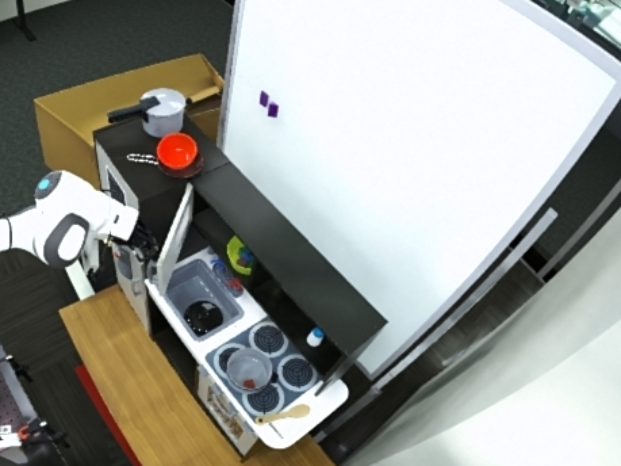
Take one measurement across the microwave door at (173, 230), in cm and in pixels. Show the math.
True size: about 27.7 cm
Edge pixels: (154, 284), (191, 184)
Size in pixels = sqrt((191 - 154)^2 + (284 - 184)^2) = 107 px
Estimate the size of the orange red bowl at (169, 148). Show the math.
True size: about 9.8 cm
Edge pixels: (160, 142), (193, 158)
Size in pixels = sqrt((193 - 160)^2 + (158 - 142)^2) = 37 px
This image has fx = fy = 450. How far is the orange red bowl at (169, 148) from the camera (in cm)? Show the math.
Depth = focal length * true size / size in pixels = 450 * 9.8 / 37 = 119.2 cm
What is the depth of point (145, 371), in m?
1.64
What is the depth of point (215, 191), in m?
1.15
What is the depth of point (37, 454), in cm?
98.9
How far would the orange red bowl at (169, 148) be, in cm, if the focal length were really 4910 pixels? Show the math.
Depth = focal length * true size / size in pixels = 4910 * 9.8 / 37 = 1300.5 cm
